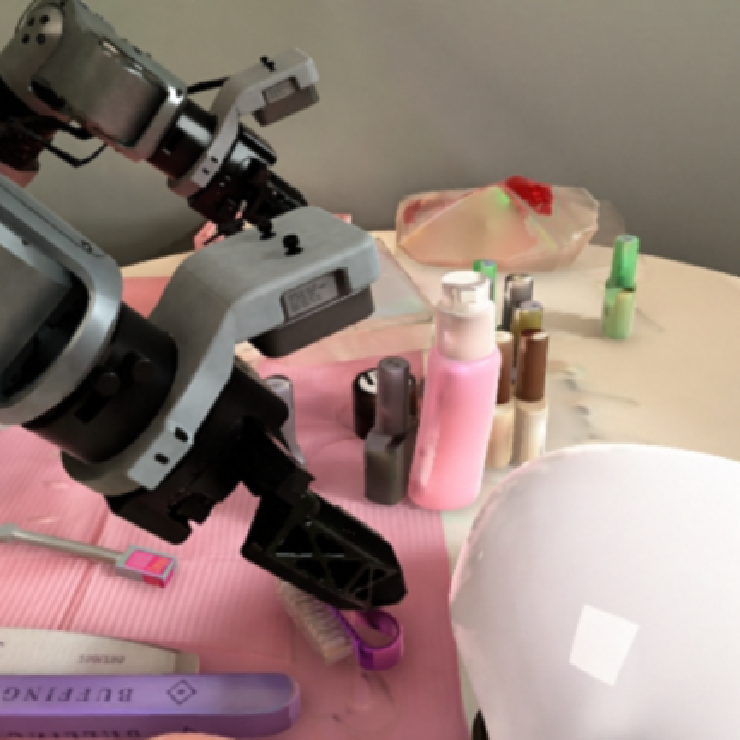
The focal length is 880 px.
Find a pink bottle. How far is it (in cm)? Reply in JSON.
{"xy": [466, 384], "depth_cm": 40.0}
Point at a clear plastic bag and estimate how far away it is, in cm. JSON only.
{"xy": [497, 221], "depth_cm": 69.8}
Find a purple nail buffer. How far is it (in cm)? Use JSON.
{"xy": [74, 698], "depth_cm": 32.6}
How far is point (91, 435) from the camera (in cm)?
26.1
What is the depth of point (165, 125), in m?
0.55
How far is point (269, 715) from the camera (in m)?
0.32
